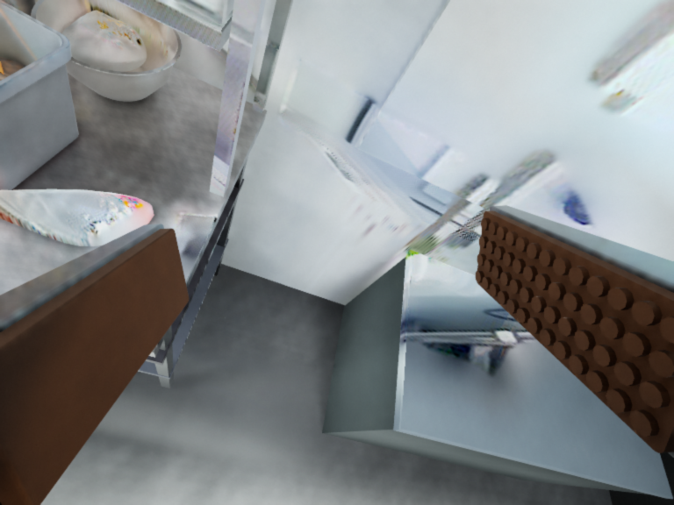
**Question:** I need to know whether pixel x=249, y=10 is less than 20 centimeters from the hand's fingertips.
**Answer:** No.

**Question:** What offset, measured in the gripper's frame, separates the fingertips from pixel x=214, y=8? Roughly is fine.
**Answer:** Left: 11 centimeters, up: 16 centimeters and forward: 37 centimeters.

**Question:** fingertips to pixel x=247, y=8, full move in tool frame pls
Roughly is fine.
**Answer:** Left: 8 centimeters, up: 16 centimeters and forward: 35 centimeters.

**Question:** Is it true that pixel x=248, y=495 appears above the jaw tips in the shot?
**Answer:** No.

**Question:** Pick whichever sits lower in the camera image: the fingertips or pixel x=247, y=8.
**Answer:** The fingertips.

